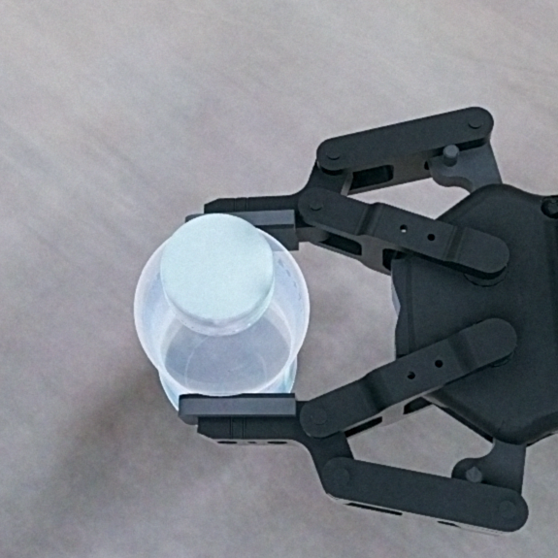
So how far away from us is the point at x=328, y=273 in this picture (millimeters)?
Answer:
454 millimetres.
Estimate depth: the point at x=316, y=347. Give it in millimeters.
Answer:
445 millimetres.
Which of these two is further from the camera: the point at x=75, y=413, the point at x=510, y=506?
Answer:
The point at x=75, y=413.
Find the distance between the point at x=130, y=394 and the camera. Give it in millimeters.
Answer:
433 millimetres.
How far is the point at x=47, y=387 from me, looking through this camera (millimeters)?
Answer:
430 millimetres.
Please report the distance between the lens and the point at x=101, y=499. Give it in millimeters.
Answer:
420 millimetres.
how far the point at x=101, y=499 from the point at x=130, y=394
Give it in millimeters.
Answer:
48 millimetres.
